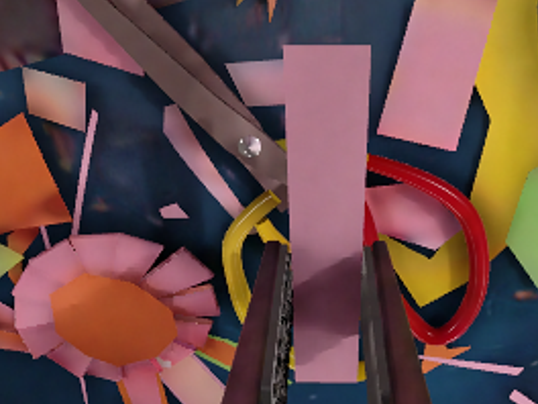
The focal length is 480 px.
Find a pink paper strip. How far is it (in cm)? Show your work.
Position in the image: (327, 147)
Opposite edges: (289, 213), (364, 213)
Size in the image = 364 - 289 = 75 px
Actual size ~ 2.0 cm
Distance from the camera = focal length * actual size / size in the image = 480 * 2.0 / 75 = 12.8 cm
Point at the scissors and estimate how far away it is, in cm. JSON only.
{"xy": [233, 133], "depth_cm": 16.3}
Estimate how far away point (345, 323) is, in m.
0.144
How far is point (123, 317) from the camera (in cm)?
20.1
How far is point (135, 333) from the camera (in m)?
0.206
